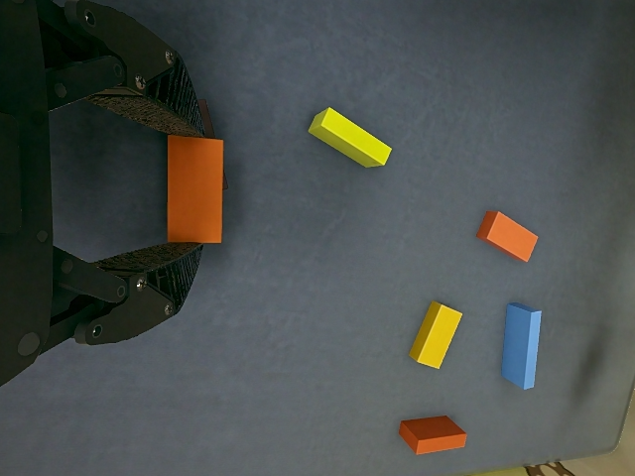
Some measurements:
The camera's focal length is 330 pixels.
Q1. Assess if the orange block at (189, 184) is at a larger distance from the camera than the red-orange block at (438, 427). Yes or no?
A1. No

Q2. whats closer to the camera the golden yellow block at (434, 330) or pixel (72, 311)
A2. pixel (72, 311)

Q3. What depth would a depth sensor at the camera report for pixel (118, 140), in centimetres? Just the number.
A3. 21.0

Q4. Quick one: depth of the blue block at (519, 350), in centimetres? Just the number.
A4. 34.2

Q5. Do you think pixel (233, 48) or pixel (432, 448) is closer to the camera?
A5. pixel (233, 48)

Q6. Can you tell me which is farther away, pixel (169, 327) or pixel (479, 216)?
A6. pixel (479, 216)

Q7. Distance of pixel (224, 321) from the lens, in centimetres? Just the number.
A7. 25.0

